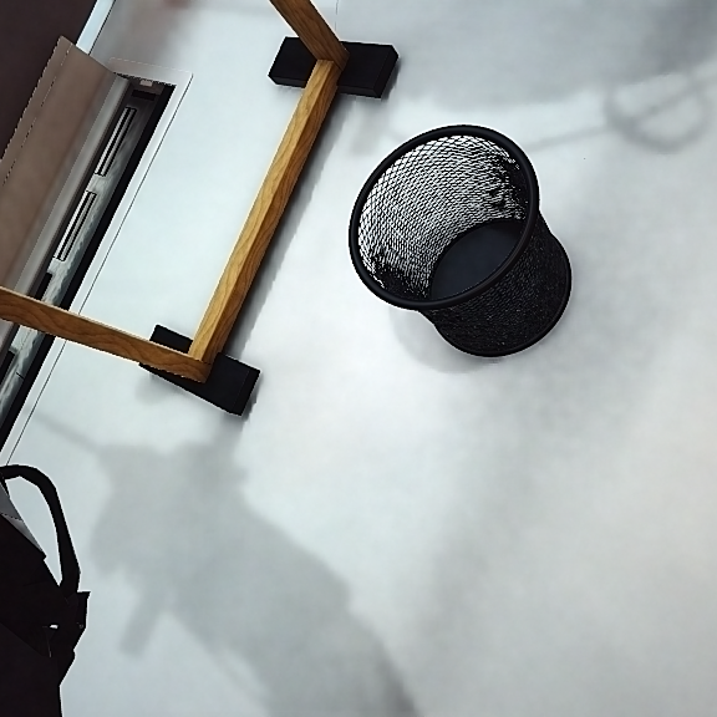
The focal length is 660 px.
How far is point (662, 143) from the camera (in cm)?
35.9
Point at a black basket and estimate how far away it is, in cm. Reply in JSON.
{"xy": [463, 295], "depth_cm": 28.3}
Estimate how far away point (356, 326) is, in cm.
42.2
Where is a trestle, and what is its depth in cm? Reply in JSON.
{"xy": [323, 71], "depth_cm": 45.7}
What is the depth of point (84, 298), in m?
0.554
